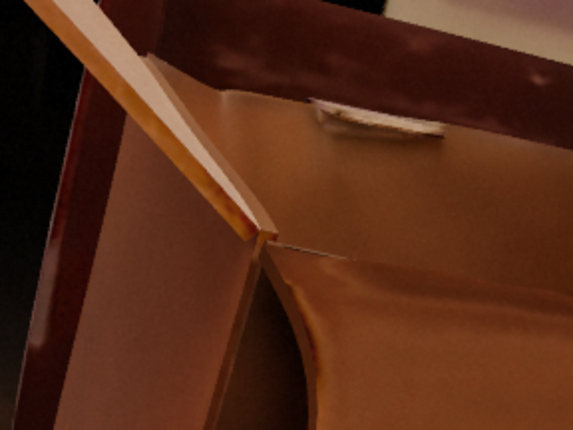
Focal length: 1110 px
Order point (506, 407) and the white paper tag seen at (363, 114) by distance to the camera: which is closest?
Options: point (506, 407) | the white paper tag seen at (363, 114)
point (506, 407)
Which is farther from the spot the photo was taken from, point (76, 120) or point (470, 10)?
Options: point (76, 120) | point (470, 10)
point (470, 10)
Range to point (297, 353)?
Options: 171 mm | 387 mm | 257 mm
171 mm
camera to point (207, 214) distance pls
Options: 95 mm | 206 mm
206 mm
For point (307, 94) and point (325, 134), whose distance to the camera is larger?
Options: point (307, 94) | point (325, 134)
point (307, 94)
